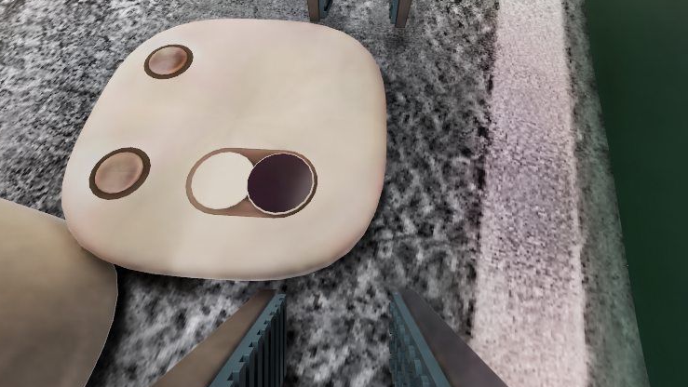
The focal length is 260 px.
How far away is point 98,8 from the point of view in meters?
0.149

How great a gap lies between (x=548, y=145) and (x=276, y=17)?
0.499ft

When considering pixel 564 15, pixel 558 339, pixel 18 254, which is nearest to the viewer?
pixel 18 254

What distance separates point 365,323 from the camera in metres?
0.085

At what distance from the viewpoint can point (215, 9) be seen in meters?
0.148

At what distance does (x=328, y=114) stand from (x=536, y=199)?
0.288 ft

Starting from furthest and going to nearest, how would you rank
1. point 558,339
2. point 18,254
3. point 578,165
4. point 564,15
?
point 564,15 > point 578,165 > point 558,339 > point 18,254

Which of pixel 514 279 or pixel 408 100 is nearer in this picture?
pixel 514 279

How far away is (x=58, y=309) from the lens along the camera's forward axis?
2.61 inches

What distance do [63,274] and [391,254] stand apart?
96mm

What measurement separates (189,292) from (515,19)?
205 millimetres

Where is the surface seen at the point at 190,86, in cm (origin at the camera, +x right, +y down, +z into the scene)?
(-5.9, -4.1, 10.0)

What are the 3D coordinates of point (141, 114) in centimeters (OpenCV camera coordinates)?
(-7.4, -2.9, 9.4)

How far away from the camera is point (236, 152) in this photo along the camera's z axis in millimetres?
88

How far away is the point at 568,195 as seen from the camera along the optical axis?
3.98 inches

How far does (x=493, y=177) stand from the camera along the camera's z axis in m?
0.105

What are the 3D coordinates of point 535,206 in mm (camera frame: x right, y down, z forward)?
(75, 5, 100)

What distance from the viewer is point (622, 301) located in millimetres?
86

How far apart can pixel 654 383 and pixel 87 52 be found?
0.944ft

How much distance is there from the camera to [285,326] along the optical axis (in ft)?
0.232

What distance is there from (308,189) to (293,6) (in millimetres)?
125

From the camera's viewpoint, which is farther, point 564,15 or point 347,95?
point 564,15
